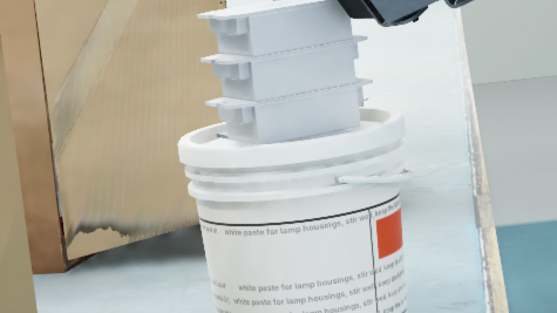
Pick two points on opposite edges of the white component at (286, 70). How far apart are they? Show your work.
Actual size ≈ 2.3 cm
Edges: (284, 51), (290, 95)
Size in the image = sqrt((290 - 284)^2 + (95 - 51)^2) = 44 px
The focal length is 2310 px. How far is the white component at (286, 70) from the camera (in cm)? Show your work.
Distance = focal length * actual size / size in the image = 2310 * 2.3 / 44 = 120.8 cm
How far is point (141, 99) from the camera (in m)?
1.448
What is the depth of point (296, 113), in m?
1.195
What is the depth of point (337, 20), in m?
1.203
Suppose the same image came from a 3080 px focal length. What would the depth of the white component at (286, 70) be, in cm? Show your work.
Distance = focal length * actual size / size in the image = 3080 * 2.3 / 44 = 161.0 cm
